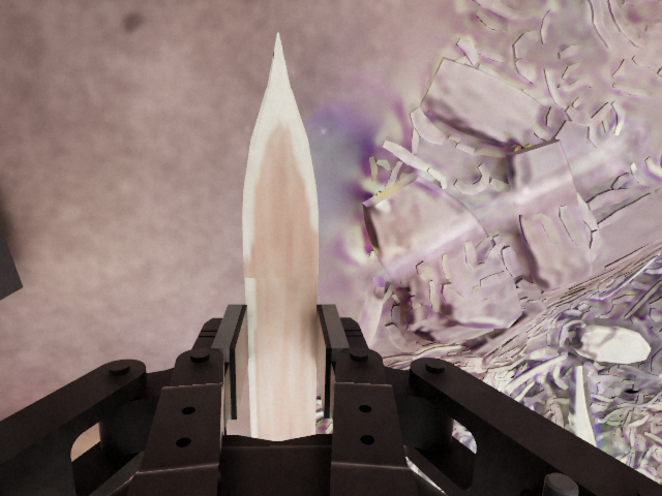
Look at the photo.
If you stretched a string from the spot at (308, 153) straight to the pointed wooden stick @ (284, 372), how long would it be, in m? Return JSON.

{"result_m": 0.079}

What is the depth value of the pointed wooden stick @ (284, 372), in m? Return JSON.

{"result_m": 0.160}

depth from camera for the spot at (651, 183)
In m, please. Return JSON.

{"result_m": 0.250}

